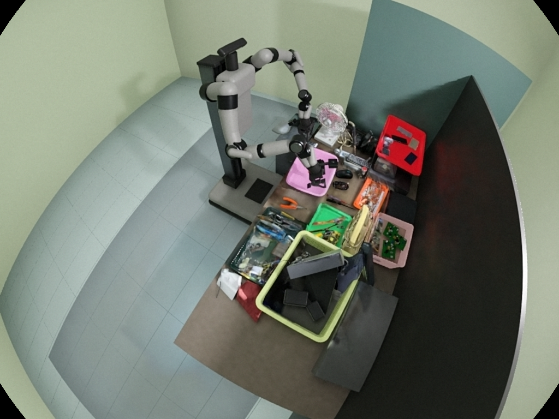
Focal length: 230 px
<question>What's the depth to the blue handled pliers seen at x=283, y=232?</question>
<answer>approx. 40.4 in</answer>
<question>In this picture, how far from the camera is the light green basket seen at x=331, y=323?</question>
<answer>approx. 30.3 in</answer>
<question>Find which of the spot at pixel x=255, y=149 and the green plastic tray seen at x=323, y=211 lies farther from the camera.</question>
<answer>the green plastic tray seen at x=323, y=211</answer>
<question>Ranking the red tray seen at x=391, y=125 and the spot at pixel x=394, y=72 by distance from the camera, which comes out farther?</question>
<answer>the red tray seen at x=391, y=125</answer>
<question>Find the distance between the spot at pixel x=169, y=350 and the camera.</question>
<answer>approx. 51.6 in</answer>
